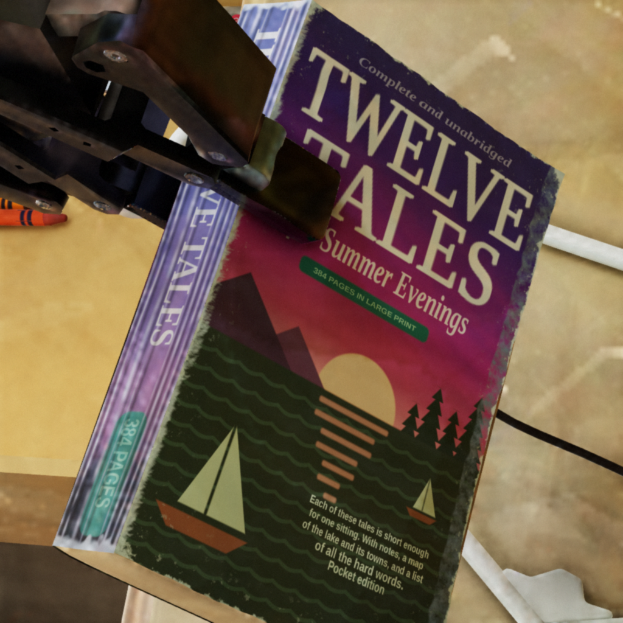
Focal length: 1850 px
Operator: please estimate depth for the point at [339, 107]
A rough figure will do. Don't use digits.
Robot: Fifty-two centimetres.
Operator: Tell me how far into the scene the point at [133, 246] sits, measured from the camera. A rough figure will do. Don't use digits.
Robot: Eighty-eight centimetres.
Operator: So how far away from us is the point at [292, 594] in this picture? A rough figure will do. Don't use digits.
Robot: Forty-nine centimetres.
Operator: For the point at [218, 103] and the point at [390, 18], which is farther from the camera?
Robot: The point at [390, 18].
Operator: If you stretched a string from the point at [98, 498] straight to the point at [390, 18], how long would it be? A rough figure will do. Don't use digits.
Robot: Twenty-nine centimetres.
Operator: the point at [373, 150] further than 100 centimetres from cam
Answer yes or no.
Robot: No.
Operator: What depth would a depth sensor at the camera report for the point at [98, 498]? A rough figure will do. Don't use digits.
Robot: Forty-seven centimetres.
